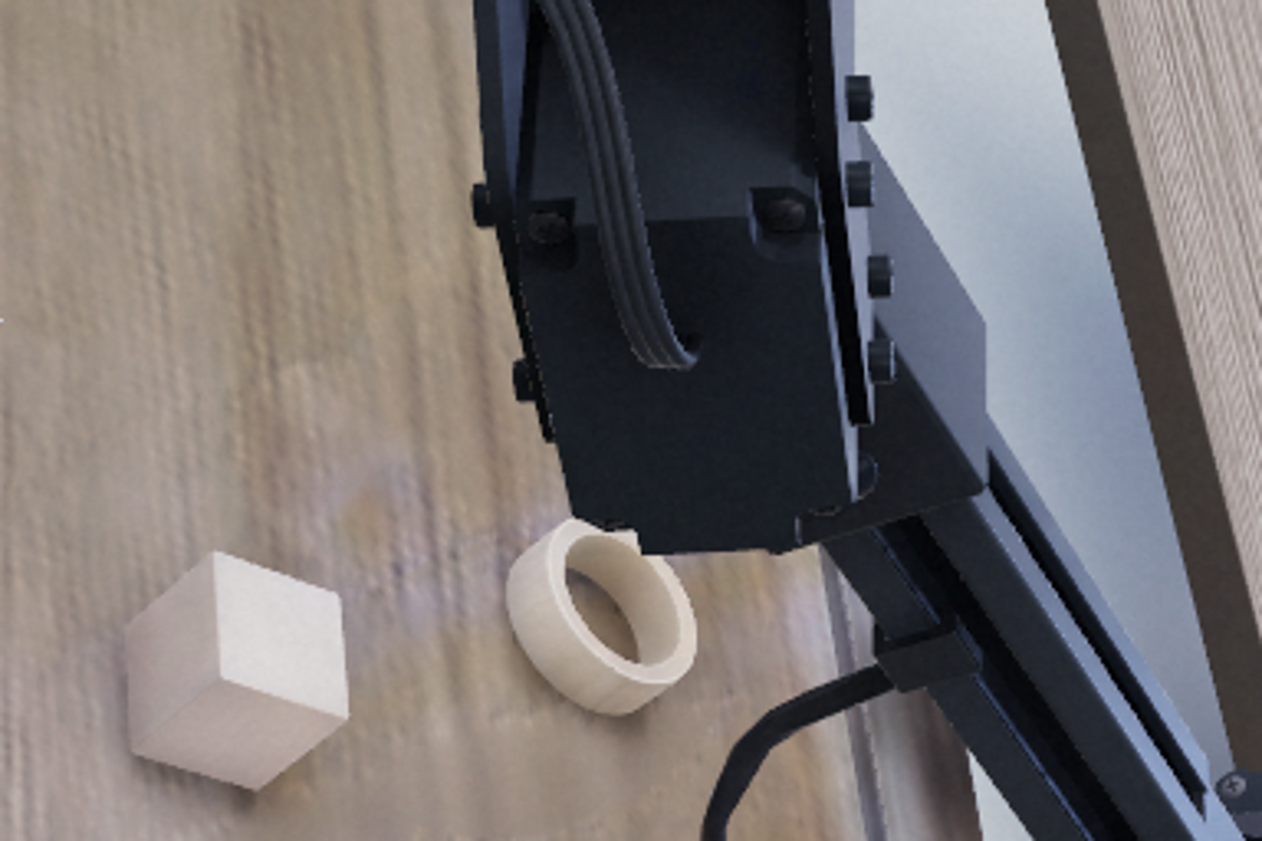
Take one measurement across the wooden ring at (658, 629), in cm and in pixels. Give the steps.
Physical size ≈ 4.1 cm
Opposite edges: (542, 537), (659, 692)
Apparent size = √((659 - 542)² + (692 - 537)²) = 194 px
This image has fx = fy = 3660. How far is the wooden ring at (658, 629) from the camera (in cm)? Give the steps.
Depth = focal length · physical size / apparent size = 3660 · 4.1 / 194 = 77.4 cm
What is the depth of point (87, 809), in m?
0.68
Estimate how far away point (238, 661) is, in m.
0.68
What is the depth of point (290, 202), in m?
0.79
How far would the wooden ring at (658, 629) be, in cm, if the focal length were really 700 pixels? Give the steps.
Depth = focal length · physical size / apparent size = 700 · 4.1 / 194 = 14.8 cm
